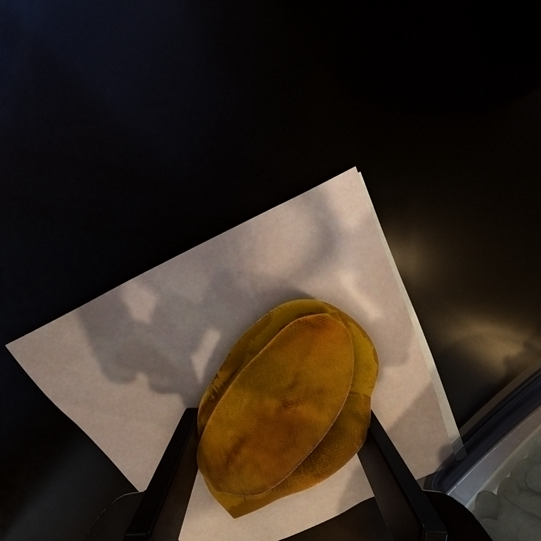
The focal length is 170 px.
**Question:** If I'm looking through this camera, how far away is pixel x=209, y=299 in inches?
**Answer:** 3.0

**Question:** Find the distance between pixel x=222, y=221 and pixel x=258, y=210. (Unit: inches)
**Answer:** 0.6

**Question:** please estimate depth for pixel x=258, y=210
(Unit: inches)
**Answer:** 2.9

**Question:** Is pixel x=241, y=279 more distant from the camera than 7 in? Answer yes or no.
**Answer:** No

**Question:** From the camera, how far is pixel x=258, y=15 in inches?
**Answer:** 2.5

